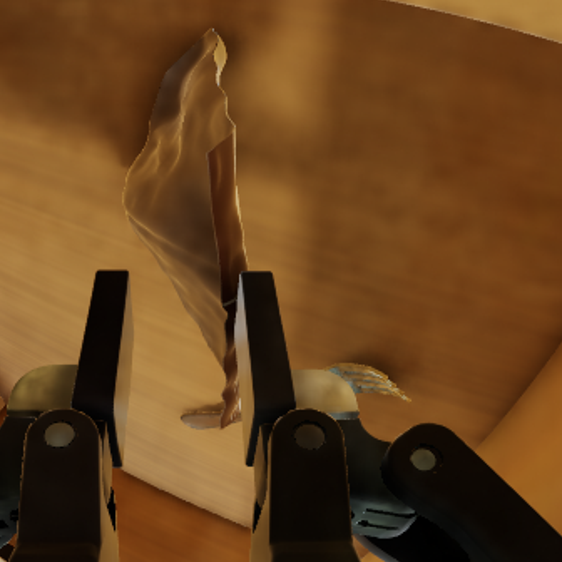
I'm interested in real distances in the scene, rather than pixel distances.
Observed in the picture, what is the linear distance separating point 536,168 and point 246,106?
95 millimetres

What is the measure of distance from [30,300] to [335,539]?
29.5cm

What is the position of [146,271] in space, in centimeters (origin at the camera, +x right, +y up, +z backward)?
(-6.3, 0.4, -24.1)

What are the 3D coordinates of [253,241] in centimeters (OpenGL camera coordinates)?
(-1.1, 1.5, -20.4)

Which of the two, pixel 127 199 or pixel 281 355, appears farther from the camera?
pixel 127 199

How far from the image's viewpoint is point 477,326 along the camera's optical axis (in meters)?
0.195

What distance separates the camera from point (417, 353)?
216mm

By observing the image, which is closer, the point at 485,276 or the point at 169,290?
the point at 485,276

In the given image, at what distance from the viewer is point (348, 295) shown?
20.6 cm

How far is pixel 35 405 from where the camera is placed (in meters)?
0.081

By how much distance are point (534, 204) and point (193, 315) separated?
0.380 feet

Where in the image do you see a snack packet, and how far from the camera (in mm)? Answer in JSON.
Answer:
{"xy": [191, 186], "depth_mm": 129}

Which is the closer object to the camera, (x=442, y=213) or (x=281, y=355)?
(x=281, y=355)

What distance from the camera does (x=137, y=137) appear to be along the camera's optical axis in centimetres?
18.7

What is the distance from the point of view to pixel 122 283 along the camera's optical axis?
0.341 feet

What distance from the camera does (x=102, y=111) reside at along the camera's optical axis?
0.183m

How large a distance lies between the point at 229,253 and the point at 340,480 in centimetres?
5.5

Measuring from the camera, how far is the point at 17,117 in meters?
0.201
